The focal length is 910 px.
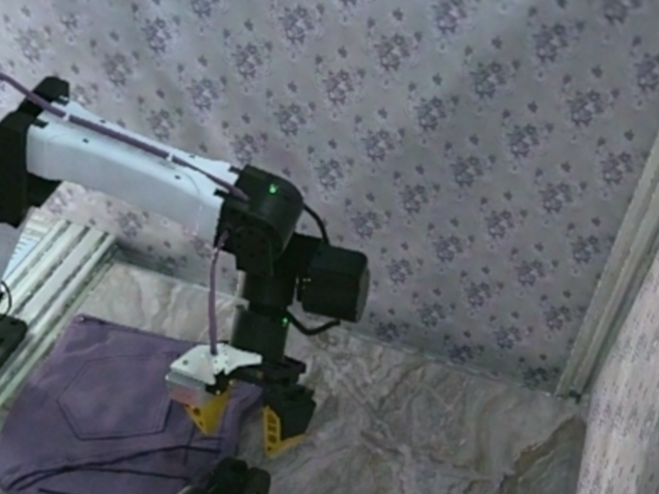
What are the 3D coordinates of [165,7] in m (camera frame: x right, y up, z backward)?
(-0.190, 0.281, -1.140)

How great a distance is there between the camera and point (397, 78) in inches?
42.91

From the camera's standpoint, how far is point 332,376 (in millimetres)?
1240

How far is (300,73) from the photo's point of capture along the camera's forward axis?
113.1 cm

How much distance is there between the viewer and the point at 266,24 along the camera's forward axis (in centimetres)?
110.6

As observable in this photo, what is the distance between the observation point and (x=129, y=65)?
121.0 cm

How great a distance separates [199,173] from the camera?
2.825ft

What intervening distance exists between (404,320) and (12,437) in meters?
0.54

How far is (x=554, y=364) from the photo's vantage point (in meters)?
1.29

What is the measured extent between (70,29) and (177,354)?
42.6 centimetres

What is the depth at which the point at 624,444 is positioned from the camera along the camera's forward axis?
3.027 feet

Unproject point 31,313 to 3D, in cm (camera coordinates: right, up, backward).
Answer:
(-39.8, -9.3, -128.5)

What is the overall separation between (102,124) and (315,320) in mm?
589

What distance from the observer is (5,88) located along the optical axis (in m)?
1.30

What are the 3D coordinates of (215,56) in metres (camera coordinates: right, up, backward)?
(-0.134, 0.230, -1.158)
